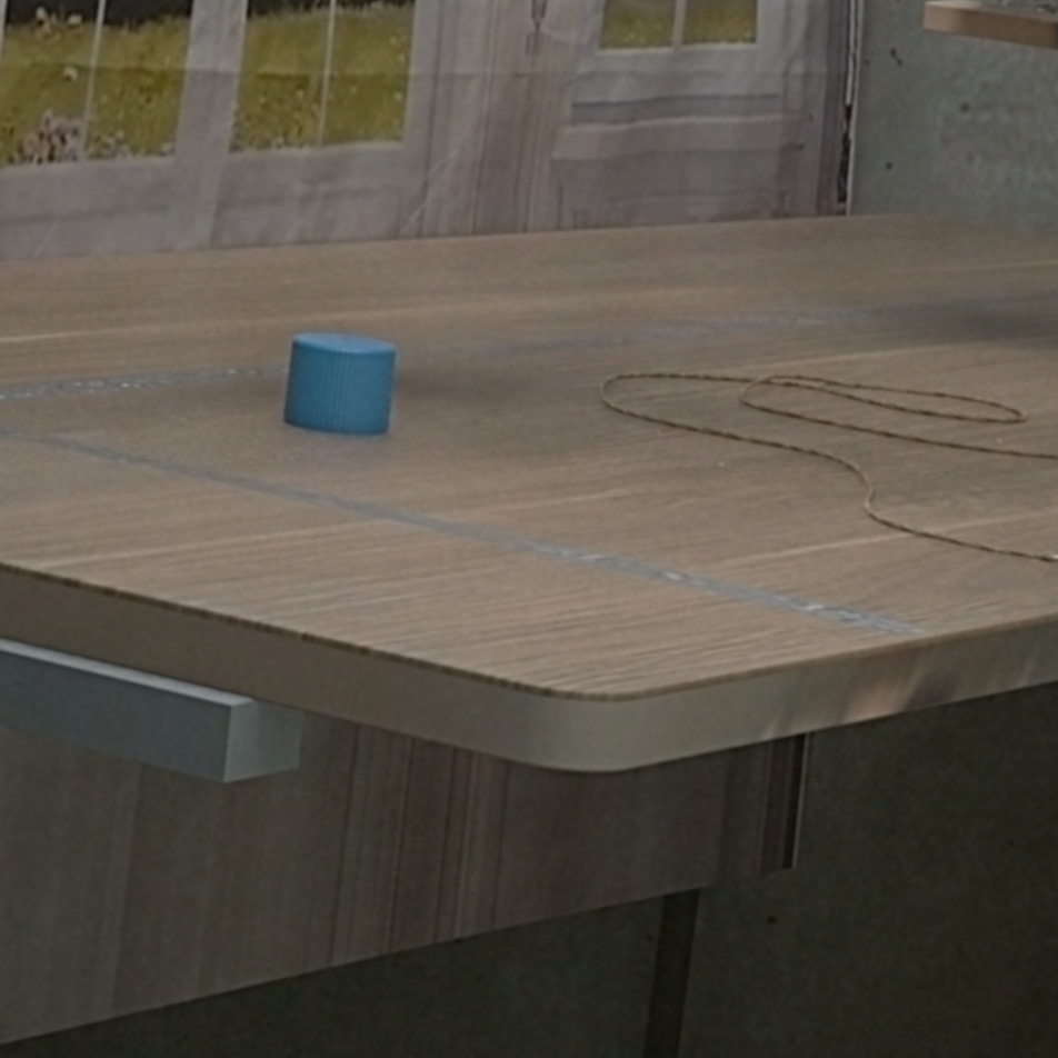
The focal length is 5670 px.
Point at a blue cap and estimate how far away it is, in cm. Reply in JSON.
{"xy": [321, 400], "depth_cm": 219.8}
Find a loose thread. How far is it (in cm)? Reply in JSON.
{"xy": [890, 523], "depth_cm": 212.2}
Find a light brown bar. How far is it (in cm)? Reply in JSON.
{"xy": [1037, 26], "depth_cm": 265.6}
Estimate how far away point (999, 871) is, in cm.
333.7
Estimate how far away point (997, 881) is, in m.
3.338
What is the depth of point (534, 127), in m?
3.003
